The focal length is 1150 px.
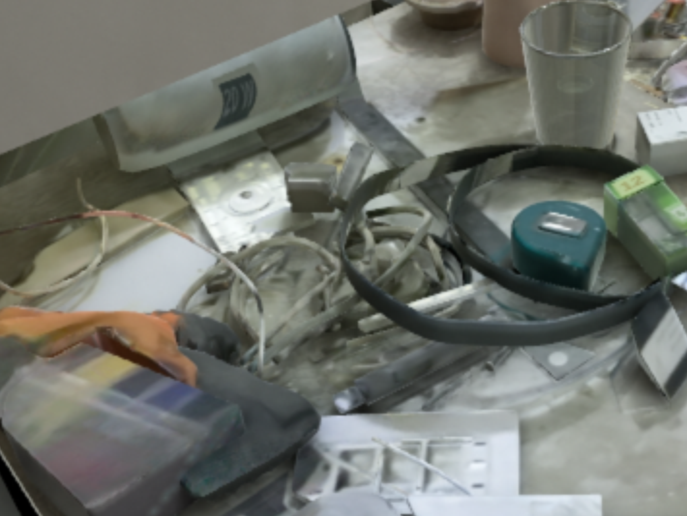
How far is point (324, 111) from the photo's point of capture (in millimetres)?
963

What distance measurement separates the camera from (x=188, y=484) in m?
0.653

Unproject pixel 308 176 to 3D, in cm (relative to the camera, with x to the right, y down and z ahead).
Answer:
(-2.5, -5.8, 82.8)

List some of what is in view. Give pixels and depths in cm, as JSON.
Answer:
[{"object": "green box", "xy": [668, 221], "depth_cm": 74.7}]

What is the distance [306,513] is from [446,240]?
257 millimetres

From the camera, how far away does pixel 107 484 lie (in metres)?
0.631

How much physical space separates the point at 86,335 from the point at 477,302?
25.4cm

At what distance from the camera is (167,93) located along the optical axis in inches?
33.81

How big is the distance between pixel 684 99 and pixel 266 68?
0.382 meters

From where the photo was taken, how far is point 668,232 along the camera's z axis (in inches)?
29.08

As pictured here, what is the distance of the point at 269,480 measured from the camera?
68.0 centimetres

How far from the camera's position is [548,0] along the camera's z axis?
0.932m

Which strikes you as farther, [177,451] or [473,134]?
[473,134]

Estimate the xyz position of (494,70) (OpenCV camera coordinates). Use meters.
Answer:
(0.129, -0.160, 0.978)

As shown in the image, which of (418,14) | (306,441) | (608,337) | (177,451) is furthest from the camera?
(418,14)

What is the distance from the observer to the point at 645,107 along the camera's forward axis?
911 mm

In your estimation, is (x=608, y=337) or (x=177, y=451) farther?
(x=608, y=337)

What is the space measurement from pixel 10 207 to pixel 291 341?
1.024ft
